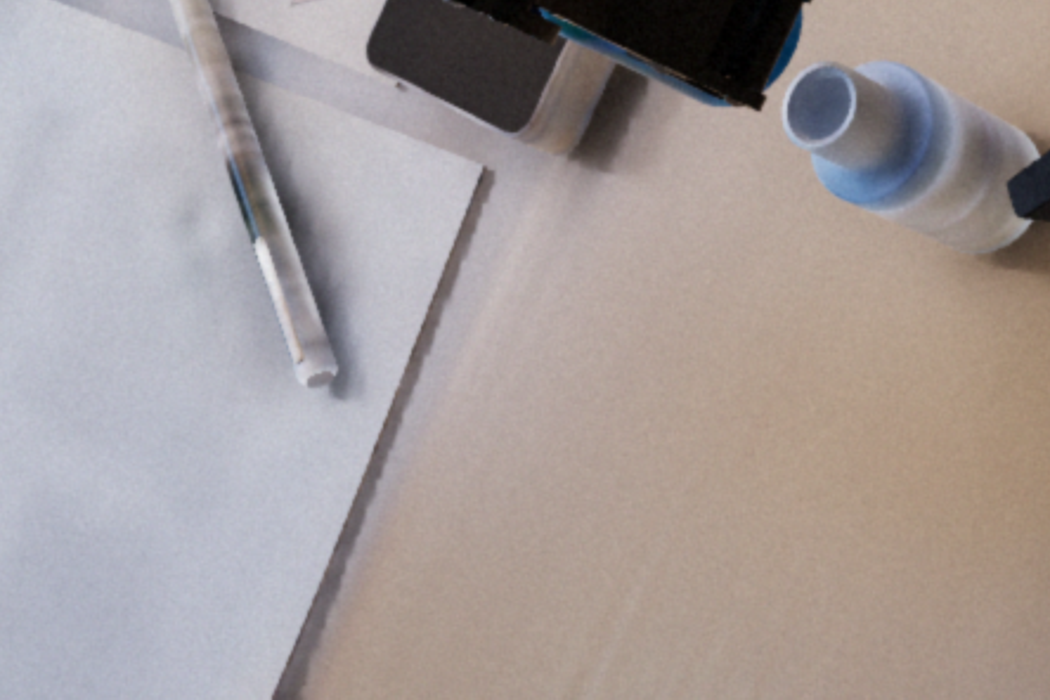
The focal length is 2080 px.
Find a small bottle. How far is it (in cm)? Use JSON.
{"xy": [869, 147], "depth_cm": 35.6}
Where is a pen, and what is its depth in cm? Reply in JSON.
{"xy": [221, 91], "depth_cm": 51.8}
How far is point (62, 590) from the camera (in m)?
0.514
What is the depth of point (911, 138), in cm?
36.2
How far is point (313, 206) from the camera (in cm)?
50.2
